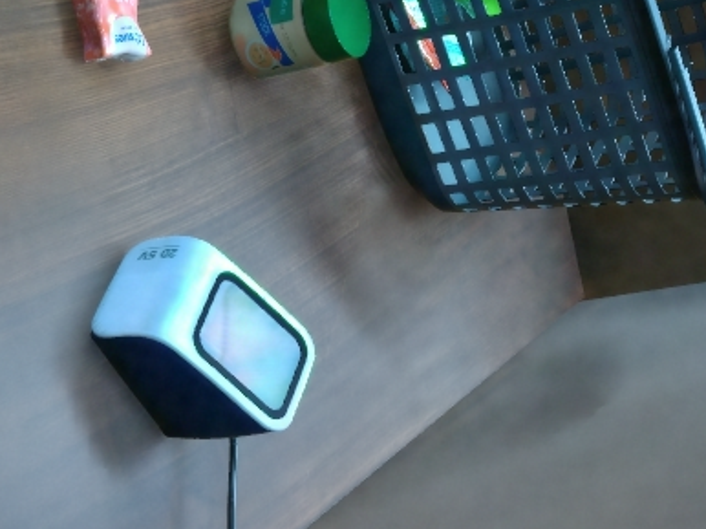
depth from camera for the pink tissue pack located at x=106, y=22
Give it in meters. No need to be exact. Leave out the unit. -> 1.2
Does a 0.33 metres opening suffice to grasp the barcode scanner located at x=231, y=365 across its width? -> yes
